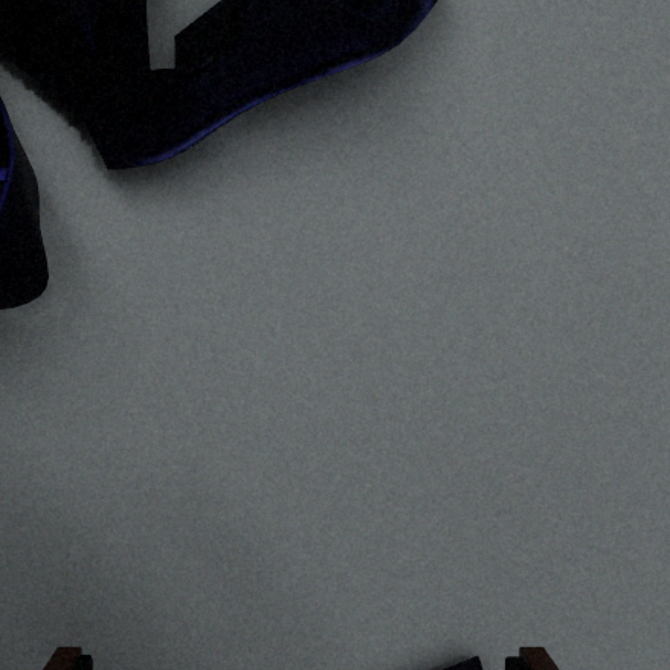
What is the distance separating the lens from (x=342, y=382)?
249 millimetres

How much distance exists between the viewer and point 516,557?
268 millimetres

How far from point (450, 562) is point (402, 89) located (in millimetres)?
196

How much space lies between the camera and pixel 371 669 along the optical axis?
0.255m

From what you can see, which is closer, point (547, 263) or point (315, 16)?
point (315, 16)

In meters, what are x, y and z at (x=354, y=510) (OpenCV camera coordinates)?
(0.007, 0.068, 0.252)

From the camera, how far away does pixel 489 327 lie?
0.863 feet

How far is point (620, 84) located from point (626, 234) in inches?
2.70

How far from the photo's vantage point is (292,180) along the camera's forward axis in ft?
0.792

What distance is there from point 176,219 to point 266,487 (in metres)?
0.110

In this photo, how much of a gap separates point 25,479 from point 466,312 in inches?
7.22

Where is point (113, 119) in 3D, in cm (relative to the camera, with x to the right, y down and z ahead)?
(-8.1, -7.9, 20.9)

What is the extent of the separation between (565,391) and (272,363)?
127mm

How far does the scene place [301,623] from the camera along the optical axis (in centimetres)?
24.8

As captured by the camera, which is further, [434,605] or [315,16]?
[434,605]

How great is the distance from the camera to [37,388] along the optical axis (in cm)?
22.2

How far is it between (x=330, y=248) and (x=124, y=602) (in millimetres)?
154

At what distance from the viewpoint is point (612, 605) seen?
0.279 meters

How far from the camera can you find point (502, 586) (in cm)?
26.7

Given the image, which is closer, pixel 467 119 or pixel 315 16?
pixel 315 16

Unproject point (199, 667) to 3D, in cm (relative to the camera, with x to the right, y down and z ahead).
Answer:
(-5.2, 12.2, 24.0)
